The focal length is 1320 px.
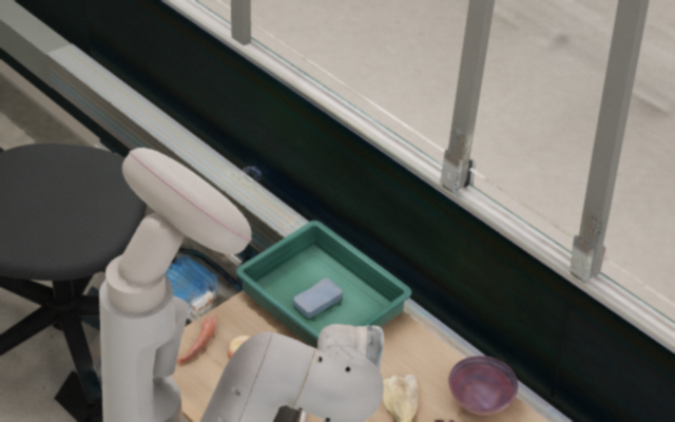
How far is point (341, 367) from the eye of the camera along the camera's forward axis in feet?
6.883

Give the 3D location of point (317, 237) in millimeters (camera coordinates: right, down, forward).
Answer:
(-48, 67, 3273)

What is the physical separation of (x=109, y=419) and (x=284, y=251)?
1.043 meters

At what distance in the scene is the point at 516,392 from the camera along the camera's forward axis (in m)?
2.903

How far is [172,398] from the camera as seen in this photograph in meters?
2.267

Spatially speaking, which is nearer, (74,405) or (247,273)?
(247,273)

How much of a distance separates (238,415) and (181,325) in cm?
19.4

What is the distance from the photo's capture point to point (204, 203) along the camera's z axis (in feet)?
6.598

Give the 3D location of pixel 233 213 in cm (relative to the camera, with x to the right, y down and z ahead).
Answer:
(-16.0, 0.4, 203.1)

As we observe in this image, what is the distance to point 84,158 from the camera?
3411mm

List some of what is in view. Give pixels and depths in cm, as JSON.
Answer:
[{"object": "purple bowl", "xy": [486, 382], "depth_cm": 298.5}, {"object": "red pepper", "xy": [207, 326], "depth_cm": 305.4}, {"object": "blue grey sponge", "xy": [307, 306], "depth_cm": 310.7}]

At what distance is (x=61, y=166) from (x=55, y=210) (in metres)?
0.167

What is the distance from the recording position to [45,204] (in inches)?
129.13

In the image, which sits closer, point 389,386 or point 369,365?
point 369,365

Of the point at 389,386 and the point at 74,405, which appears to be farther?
the point at 74,405

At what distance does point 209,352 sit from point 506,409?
68.9 cm

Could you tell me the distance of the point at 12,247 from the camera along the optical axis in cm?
316.4

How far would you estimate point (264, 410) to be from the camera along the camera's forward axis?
2.108m
